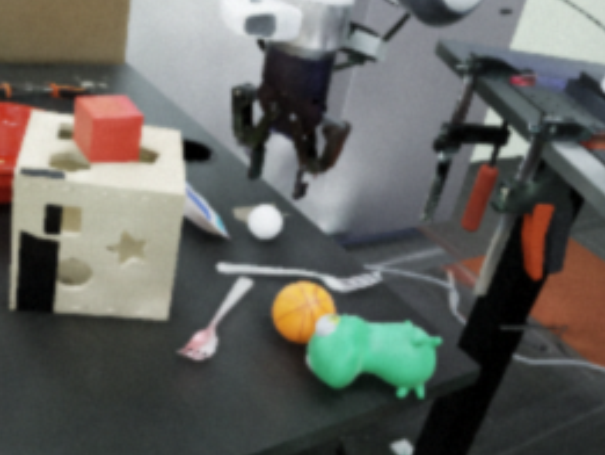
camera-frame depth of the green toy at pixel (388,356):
75 cm.
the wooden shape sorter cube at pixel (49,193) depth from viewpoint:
71 cm.
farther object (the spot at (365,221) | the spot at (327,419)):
The spot at (365,221).
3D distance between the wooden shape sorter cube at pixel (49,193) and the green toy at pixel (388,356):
33 cm.
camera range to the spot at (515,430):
188 cm.
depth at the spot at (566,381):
211 cm.
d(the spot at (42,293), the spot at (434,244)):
200 cm.
